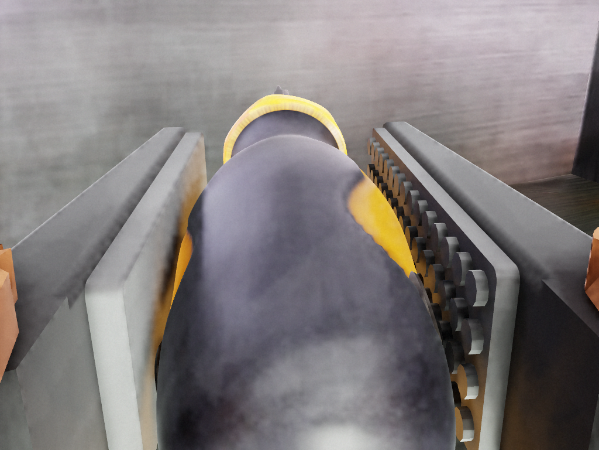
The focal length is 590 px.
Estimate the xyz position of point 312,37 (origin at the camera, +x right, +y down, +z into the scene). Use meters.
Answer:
(0.006, -0.094, 0.297)

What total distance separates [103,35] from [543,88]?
10.47 inches

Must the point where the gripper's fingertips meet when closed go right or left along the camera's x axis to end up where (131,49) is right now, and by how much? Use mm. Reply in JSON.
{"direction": "left", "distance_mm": 72}

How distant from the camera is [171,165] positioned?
0.272 ft

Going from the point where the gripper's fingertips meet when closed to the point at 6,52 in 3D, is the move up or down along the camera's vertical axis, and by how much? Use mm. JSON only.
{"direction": "up", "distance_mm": 63}

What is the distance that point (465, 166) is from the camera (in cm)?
7.6

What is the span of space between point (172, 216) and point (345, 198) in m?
0.02

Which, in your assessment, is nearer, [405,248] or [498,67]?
[405,248]

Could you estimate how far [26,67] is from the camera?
0.25 m

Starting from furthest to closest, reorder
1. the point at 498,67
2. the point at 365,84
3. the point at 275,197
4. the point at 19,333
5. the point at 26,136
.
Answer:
the point at 498,67, the point at 365,84, the point at 26,136, the point at 275,197, the point at 19,333

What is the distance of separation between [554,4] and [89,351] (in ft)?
1.24

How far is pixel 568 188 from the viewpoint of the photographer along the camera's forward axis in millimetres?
383

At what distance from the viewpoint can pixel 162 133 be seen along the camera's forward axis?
0.10m

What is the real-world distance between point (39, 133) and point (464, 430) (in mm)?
249

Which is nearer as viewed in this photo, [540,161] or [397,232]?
[397,232]

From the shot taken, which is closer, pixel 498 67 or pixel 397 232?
pixel 397 232

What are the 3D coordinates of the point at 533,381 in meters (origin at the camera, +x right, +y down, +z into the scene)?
(0.018, 0.012, 0.047)

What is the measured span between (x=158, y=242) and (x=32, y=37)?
22.1 cm

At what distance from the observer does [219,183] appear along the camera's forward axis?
74 mm

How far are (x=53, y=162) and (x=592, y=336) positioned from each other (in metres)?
0.27

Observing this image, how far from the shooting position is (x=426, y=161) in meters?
0.08

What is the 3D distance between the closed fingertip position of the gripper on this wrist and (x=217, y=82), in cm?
19.0

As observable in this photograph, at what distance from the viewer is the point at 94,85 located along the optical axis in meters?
0.26

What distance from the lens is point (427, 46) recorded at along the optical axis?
327mm

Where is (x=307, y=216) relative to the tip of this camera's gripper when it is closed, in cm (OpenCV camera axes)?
(0.3, 0.6, -5.1)

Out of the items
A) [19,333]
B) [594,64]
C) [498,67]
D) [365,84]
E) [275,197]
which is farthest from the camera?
[594,64]

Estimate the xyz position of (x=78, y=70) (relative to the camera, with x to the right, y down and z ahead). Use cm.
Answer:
(-9.6, -6.7, 25.7)
